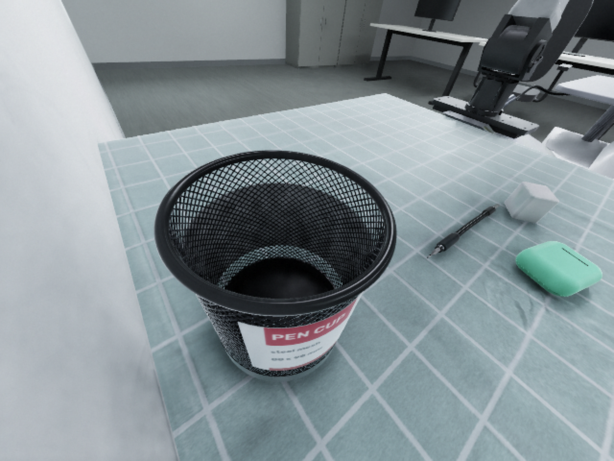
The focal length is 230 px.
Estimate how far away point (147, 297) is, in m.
0.161
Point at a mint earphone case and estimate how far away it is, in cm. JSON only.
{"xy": [569, 279], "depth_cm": 17.9}
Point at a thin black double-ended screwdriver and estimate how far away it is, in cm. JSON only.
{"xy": [443, 244], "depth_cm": 21.0}
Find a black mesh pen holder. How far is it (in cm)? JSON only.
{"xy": [266, 337], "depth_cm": 8.1}
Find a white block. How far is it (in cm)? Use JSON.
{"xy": [532, 210], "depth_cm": 24.9}
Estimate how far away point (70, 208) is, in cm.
11.4
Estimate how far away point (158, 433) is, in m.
0.098
